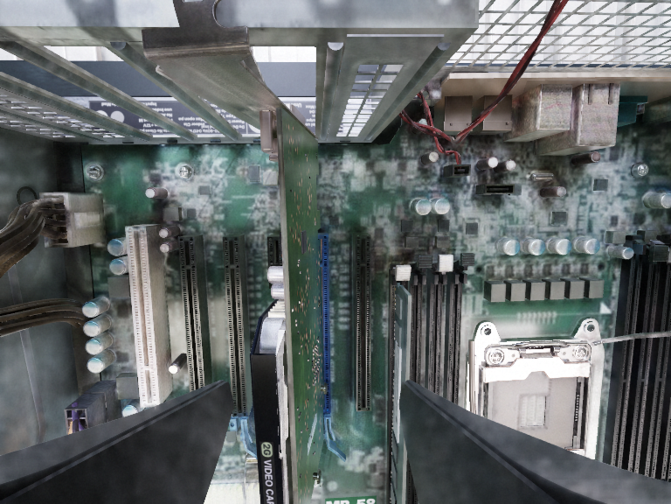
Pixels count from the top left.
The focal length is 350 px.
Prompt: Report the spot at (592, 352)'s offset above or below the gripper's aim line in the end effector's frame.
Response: down 2.1 in

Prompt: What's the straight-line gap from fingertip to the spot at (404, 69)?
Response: roughly 3.6 in

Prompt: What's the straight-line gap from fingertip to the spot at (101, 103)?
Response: roughly 6.5 in

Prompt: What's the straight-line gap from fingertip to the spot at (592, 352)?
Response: roughly 6.6 in

